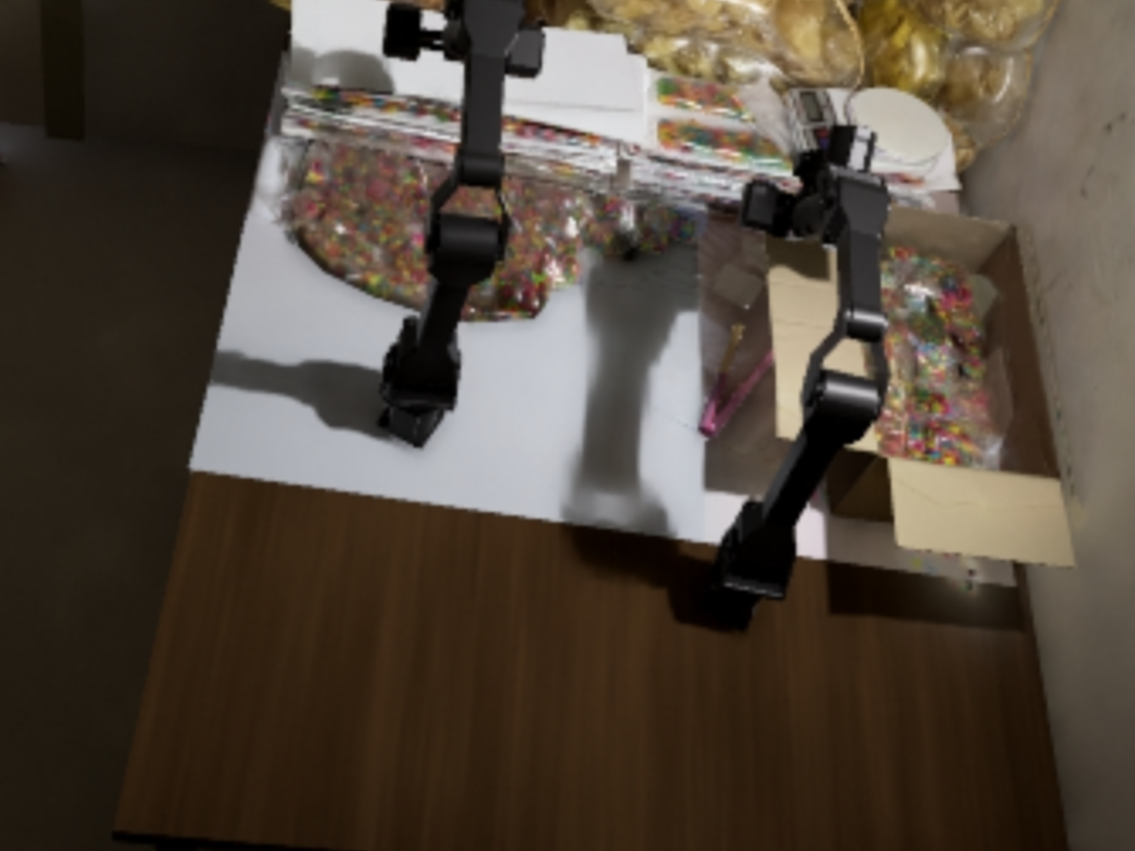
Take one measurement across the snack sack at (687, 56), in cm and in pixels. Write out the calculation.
Real size ≈ 25.5 cm
Endpoints: (626, 42), (792, 81)
Apparent size = √((792 − 626)² + (81 − 42)²) = 171 px
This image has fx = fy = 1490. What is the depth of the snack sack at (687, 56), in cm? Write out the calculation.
Distance from the camera = focal length × real size ÷ apparent size = 1490 × 25.5 ÷ 171 = 222.2 cm
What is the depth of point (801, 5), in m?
2.173
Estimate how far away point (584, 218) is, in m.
2.084
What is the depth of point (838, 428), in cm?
161.0
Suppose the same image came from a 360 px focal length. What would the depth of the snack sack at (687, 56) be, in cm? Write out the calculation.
Distance from the camera = focal length × real size ÷ apparent size = 360 × 25.5 ÷ 171 = 53.7 cm
